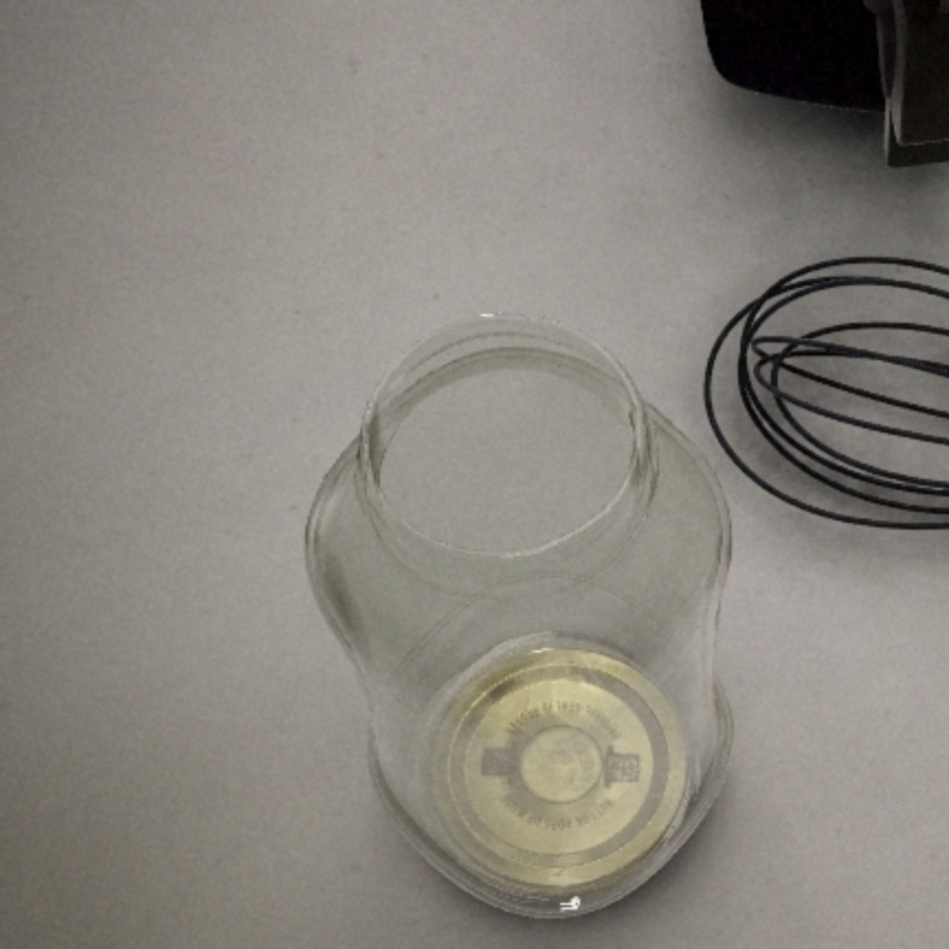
The width of the clear container is 8.3 cm.
